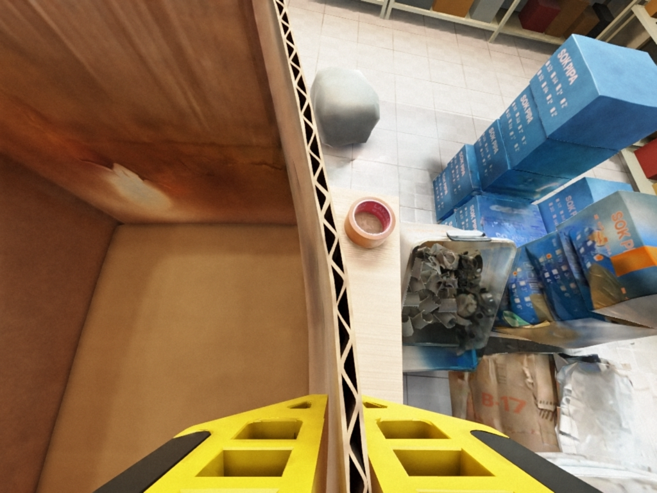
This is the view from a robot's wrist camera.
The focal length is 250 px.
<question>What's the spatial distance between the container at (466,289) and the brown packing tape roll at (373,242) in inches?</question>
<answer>27.5 inches</answer>
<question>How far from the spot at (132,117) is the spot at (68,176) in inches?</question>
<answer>6.0 inches</answer>
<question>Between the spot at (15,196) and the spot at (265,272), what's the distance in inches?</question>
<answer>11.1 inches</answer>
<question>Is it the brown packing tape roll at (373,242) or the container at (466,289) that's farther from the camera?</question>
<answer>The container</answer>
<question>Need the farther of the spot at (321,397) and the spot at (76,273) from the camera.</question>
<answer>The spot at (76,273)</answer>
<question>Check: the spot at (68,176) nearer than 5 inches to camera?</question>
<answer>No</answer>
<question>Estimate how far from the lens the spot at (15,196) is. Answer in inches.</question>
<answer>10.5 inches</answer>
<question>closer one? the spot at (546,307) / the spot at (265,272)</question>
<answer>The spot at (265,272)</answer>
